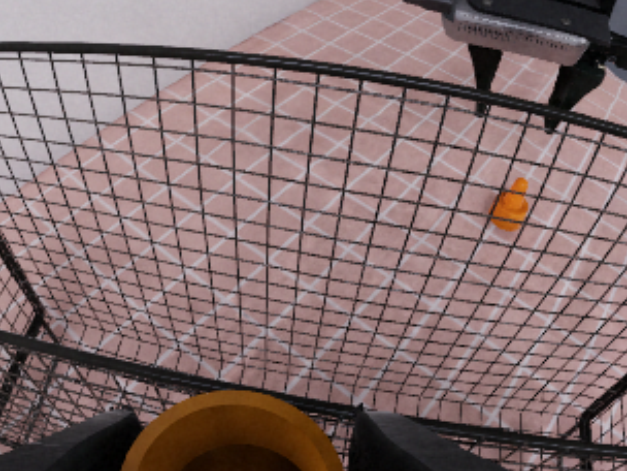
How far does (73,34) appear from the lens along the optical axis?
0.407 metres

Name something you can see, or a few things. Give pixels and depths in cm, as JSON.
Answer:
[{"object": "black wire container", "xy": [316, 405], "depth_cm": 13.2}]

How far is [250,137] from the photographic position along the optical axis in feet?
1.612

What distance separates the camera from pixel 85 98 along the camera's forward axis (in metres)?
0.457

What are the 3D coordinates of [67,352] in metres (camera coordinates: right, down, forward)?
(-0.067, 0.031, 0.135)

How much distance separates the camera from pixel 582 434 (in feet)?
0.936

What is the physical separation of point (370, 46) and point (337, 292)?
35.0 centimetres

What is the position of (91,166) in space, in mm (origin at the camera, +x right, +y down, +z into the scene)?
(-198, -64, 460)

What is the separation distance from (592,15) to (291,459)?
30.1 centimetres

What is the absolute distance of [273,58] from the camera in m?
0.151

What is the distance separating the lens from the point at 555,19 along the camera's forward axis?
26.7 centimetres

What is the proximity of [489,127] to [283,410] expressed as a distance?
522 mm

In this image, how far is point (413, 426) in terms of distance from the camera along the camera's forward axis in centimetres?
6.5

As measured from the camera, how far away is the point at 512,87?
0.585 m
